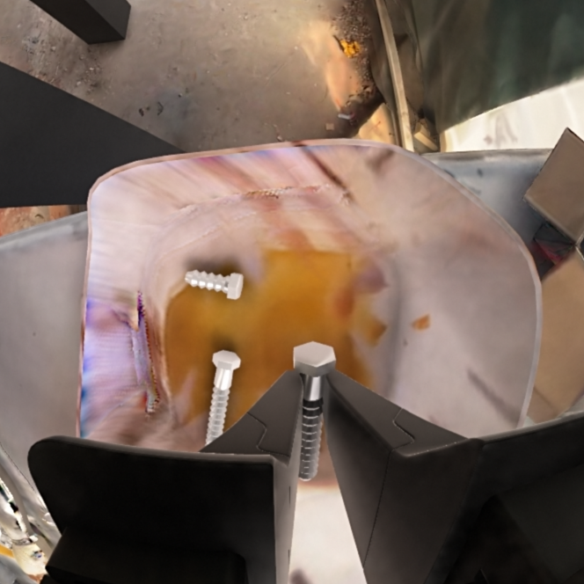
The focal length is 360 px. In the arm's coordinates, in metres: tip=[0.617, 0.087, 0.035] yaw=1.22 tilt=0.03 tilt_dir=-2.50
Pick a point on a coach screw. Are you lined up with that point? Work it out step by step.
Coach screw: pixel (229, 360)
Going straight down, the gripper lands at: (299, 330)
Offset right in the image ≈ -0.029 m
Offset up in the image ≈ -0.010 m
Image right, in the arm's axes = (cos(yaw), sin(yaw)) = (cos(1.22), sin(1.22)) = (0.344, 0.939)
Image up, in the arm's axes = (-sin(yaw), cos(yaw)) = (-0.939, 0.344)
Move = offset right · image right + offset up · image up = -0.029 · (0.344, 0.939) + (-0.010) · (-0.939, 0.344) = (-0.001, -0.031) m
Goal = tip + move = (0.617, 0.087) + (-0.001, -0.031) = (0.616, 0.056) m
Length of the move = √((-0.001)² + (-0.031)²) = 0.031 m
Lined up (within 0.02 m)? 0.031 ≥ 0.02, so no
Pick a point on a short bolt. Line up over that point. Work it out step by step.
Short bolt: pixel (229, 284)
Going straight down, the gripper lands at: (299, 330)
Offset right in the image ≈ -0.027 m
Offset up in the image ≈ 0.022 m
Image right, in the arm's axes = (cos(yaw), sin(yaw)) = (cos(1.22), sin(1.22)) = (0.344, 0.939)
Image up, in the arm's axes = (-sin(yaw), cos(yaw)) = (-0.939, 0.344)
Move = offset right · image right + offset up · image up = -0.027 · (0.344, 0.939) + 0.022 · (-0.939, 0.344) = (-0.030, -0.018) m
Goal = tip + move = (0.617, 0.087) + (-0.030, -0.018) = (0.587, 0.069) m
Length of the move = √((-0.030)² + (-0.018)²) = 0.035 m
Lined up to begin with (within 0.02 m)? 0.035 ≥ 0.02, so no
